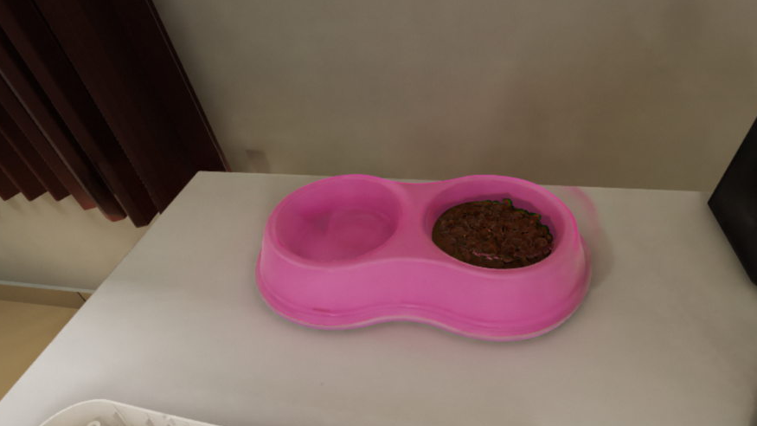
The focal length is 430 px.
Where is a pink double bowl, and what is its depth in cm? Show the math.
Location: (357, 260)
Opposite edges: (262, 242), (591, 264)
Size in the image = √((591 - 262)² + (264 - 242)²) = 330 px
Actual size ≈ 20.5 cm
Distance from the camera = focal length · actual size / size in the image = 430 · 20.5 / 330 = 26.7 cm
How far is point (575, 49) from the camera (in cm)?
58.7
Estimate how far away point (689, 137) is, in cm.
63.8
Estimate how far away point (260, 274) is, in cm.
29.5
